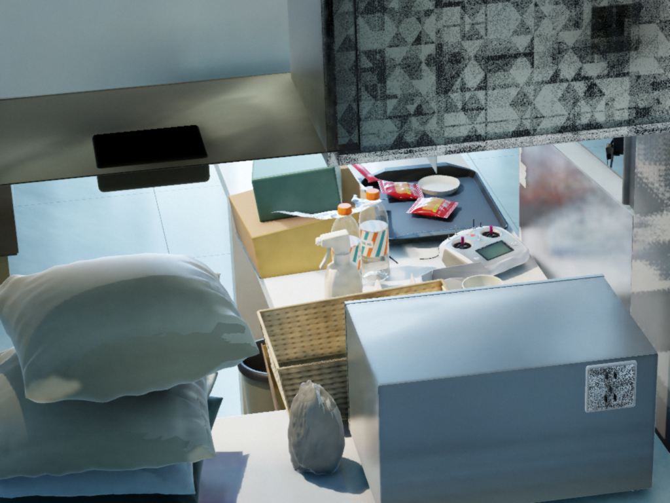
> State how much farther from the camera the paper dish near x=438, y=183 is than the pillow near x=142, y=316. (Unit: cm) No need to be exact. Write numbers in words.
One hundred seventy-two centimetres.
> What depth does the camera see the spot at x=195, y=456 at? (Unit: cm) No need to be exact. Write numbers in words.
Two hundred ninety-six centimetres.
> How far is the paper dish near x=438, y=183 located from the pillow near x=142, y=316? (Unit: cm) No need to be exact. Write numbers in words.
One hundred eighty-three centimetres.
> how far away is the spot at x=339, y=363 from the camera in this shot
(Unit: cm) No need to be exact. Write numbers in words.
Three hundred fifty-two centimetres.
> How far off is the spot at x=8, y=40 from the spot at x=343, y=61? (Unit: cm) No need to be exact. Write numbers in words.
Sixty centimetres.
> Say how far the spot at x=118, y=500 is from the spot at x=51, y=156. (Unit: cm) No need to be exact. Write numbers in words.
Sixty-five centimetres.
> What depth does the camera see the spot at x=343, y=61 at? (Unit: cm) No need to be exact. Write numbers in words.
Two hundred seventy-six centimetres.
